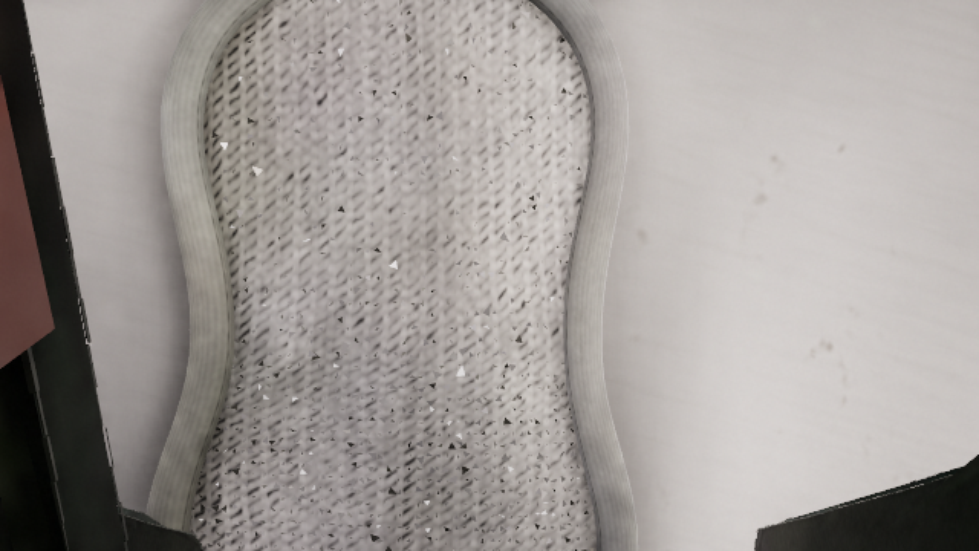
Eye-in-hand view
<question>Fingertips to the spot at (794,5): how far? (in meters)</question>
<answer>0.132</answer>
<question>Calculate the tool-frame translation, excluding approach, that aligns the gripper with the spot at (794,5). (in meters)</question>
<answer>0.072 right, 0.066 up</answer>
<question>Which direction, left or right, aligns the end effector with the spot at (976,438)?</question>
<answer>right</answer>
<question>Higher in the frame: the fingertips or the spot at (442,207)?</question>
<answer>the spot at (442,207)</answer>
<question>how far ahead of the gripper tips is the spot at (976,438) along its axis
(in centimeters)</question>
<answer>5.0</answer>
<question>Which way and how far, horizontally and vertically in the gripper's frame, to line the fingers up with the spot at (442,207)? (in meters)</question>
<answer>0.007 left, 0.029 up</answer>
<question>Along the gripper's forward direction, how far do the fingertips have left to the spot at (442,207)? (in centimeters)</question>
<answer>4.6</answer>
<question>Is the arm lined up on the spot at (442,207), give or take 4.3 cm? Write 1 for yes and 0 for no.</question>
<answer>1</answer>
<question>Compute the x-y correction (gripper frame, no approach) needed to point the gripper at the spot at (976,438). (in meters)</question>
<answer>0.111 right, 0.025 down</answer>
